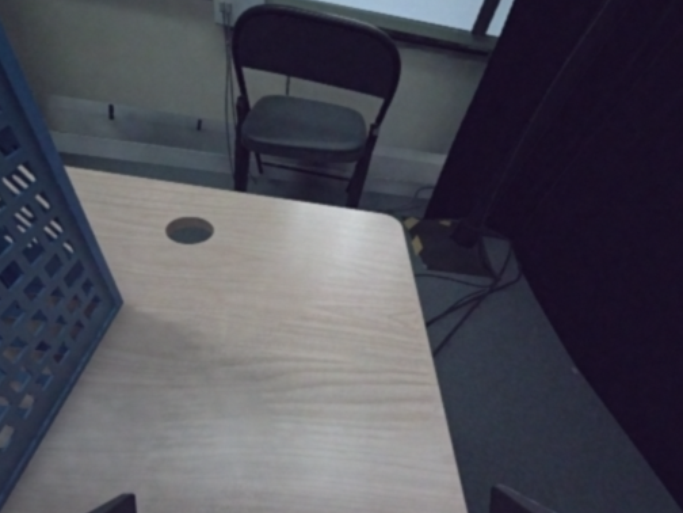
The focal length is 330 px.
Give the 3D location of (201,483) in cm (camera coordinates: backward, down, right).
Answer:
(-19.5, 14.4, -9.0)

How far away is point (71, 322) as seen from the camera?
20.7cm

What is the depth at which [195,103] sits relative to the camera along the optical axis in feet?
4.605

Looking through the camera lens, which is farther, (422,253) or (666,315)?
(422,253)

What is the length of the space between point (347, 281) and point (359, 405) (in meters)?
0.129

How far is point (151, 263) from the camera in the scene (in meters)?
0.306

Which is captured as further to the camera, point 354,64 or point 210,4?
point 210,4

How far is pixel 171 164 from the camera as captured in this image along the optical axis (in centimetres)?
149.8

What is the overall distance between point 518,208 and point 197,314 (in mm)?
1503

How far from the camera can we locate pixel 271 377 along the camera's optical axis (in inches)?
10.01

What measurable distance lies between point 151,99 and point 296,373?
155.0 centimetres

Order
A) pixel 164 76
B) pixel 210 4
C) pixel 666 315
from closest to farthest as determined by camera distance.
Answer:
pixel 666 315 < pixel 210 4 < pixel 164 76

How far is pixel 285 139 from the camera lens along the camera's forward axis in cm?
100.4

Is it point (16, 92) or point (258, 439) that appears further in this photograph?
point (258, 439)

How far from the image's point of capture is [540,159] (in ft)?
4.288

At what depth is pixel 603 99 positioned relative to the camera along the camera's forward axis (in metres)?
1.198

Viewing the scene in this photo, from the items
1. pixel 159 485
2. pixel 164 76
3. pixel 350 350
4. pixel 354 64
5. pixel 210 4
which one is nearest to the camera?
pixel 159 485

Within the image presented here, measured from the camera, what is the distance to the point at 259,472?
20.7 centimetres

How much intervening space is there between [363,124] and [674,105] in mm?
860

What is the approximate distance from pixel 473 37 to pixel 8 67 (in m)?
1.540

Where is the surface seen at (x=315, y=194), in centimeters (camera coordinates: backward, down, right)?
(-157.7, -28.6, -13.6)

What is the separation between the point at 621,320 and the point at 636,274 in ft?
0.481

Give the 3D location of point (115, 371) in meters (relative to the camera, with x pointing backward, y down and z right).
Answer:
(-0.230, 0.086, -0.170)
